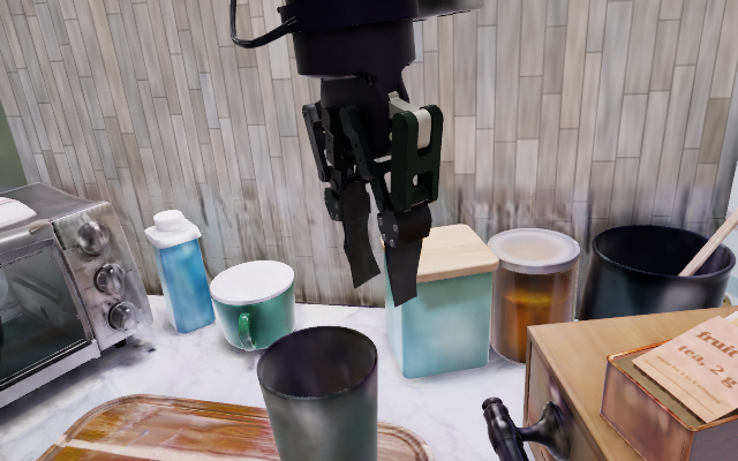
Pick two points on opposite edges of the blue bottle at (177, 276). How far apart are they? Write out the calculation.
True span ≈ 6.4 cm
Opposite edges: (161, 282), (205, 269)
Apparent span = √((205 - 161)² + (282 - 269)²) = 46 px
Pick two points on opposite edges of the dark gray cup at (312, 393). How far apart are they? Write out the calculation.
True span ≈ 8.5 cm
Opposite edges: (261, 393), (377, 393)
Apparent span = 377 - 261 = 116 px
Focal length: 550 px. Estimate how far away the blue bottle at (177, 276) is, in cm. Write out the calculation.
Distance = focal length × true span / apparent span = 550 × 6.4 / 46 = 76.5 cm
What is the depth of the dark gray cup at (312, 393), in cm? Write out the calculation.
Distance = focal length × true span / apparent span = 550 × 8.5 / 116 = 40.3 cm
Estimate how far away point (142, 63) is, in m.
0.748
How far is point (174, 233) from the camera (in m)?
0.743
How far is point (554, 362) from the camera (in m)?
0.472
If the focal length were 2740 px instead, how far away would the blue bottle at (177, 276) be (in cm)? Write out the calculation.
Distance = focal length × true span / apparent span = 2740 × 6.4 / 46 = 381.2 cm
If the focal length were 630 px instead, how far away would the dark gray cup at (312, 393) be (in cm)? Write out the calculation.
Distance = focal length × true span / apparent span = 630 × 8.5 / 116 = 46.2 cm
